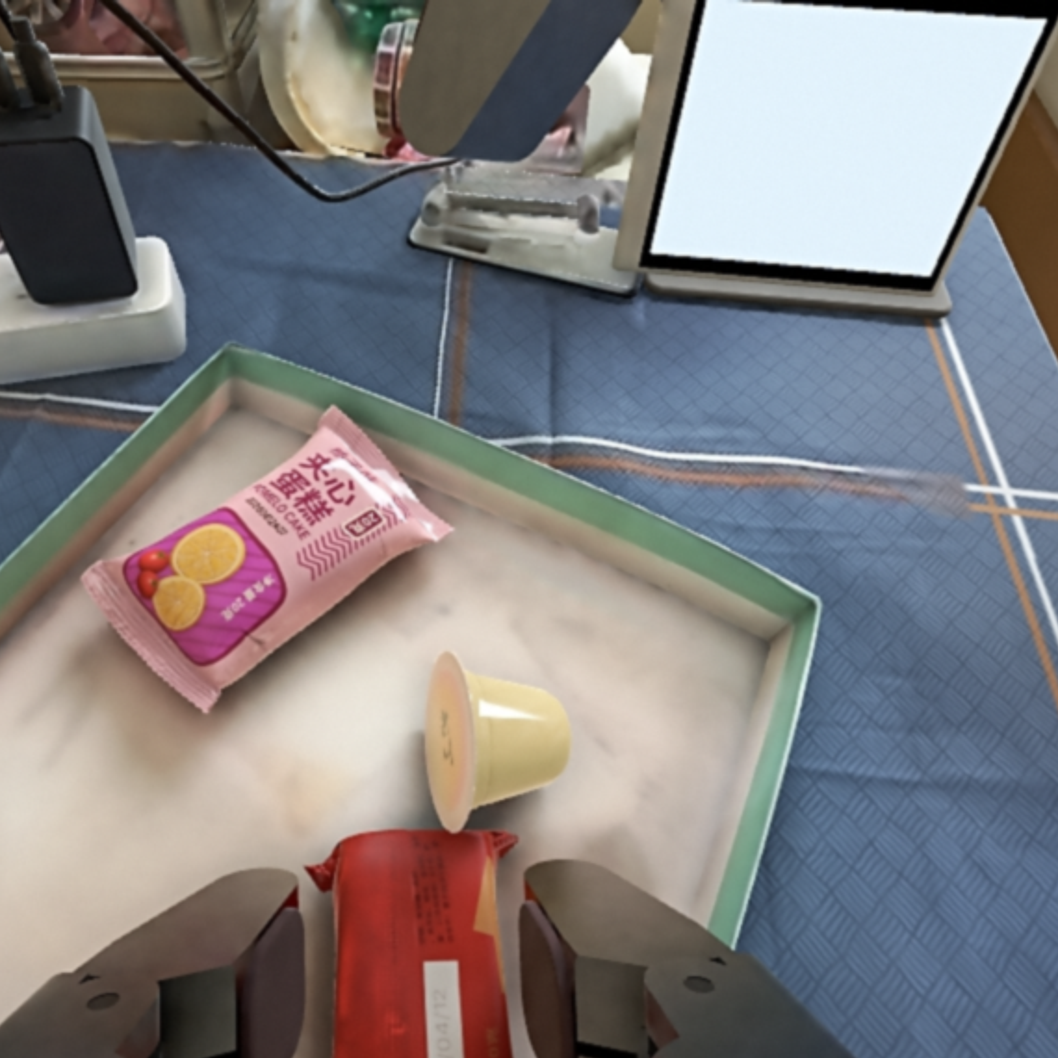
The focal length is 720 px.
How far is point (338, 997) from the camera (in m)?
0.176
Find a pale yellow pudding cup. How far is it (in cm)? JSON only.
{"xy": [516, 745], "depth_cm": 19.5}
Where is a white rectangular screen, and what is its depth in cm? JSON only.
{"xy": [890, 160], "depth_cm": 30.2}
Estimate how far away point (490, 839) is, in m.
0.200
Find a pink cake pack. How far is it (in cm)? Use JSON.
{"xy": [247, 606], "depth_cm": 22.0}
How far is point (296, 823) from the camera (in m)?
0.214
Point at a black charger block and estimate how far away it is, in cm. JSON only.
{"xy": [26, 193], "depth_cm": 25.3}
